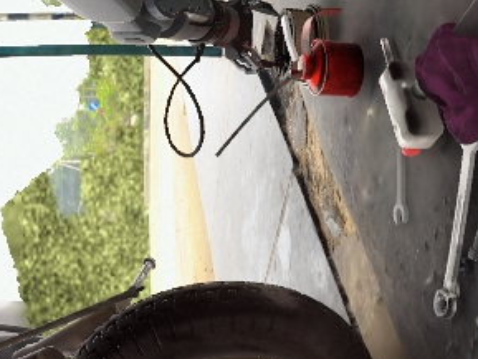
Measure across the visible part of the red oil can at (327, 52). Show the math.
Actual size ≈ 8.6 cm
Endpoints: (303, 52), (362, 52)
Size in pixels = 362 − 303 = 59 px
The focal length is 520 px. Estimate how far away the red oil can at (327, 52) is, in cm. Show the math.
Depth = focal length × actual size / size in pixels = 520 × 8.6 / 59 = 75.8 cm
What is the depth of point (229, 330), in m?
0.546
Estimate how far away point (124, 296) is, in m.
0.606
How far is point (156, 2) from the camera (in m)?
0.544
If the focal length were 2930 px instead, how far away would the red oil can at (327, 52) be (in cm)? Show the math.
Depth = focal length × actual size / size in pixels = 2930 × 8.6 / 59 = 427.1 cm
